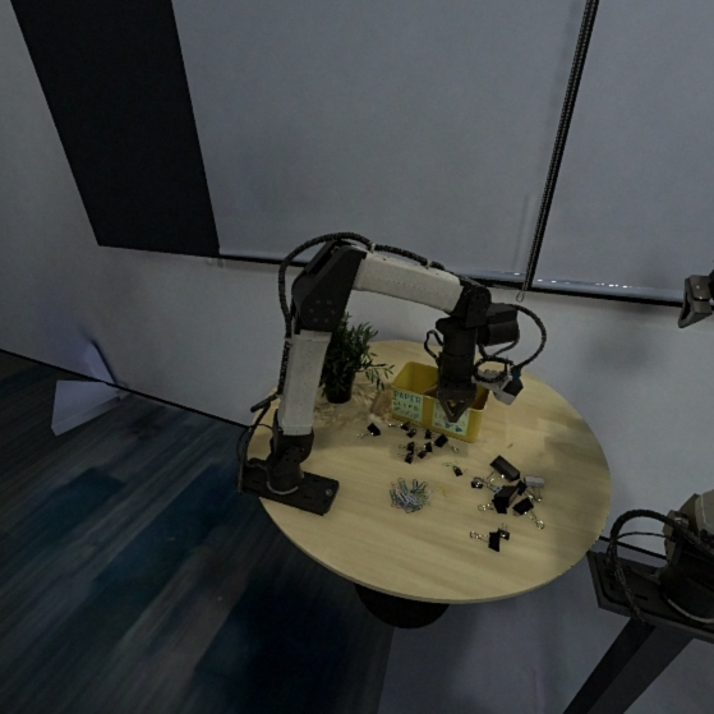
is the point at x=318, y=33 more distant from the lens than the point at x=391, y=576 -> yes
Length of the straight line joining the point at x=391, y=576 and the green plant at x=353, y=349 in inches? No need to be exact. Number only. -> 17
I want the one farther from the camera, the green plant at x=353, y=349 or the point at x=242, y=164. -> point at x=242, y=164
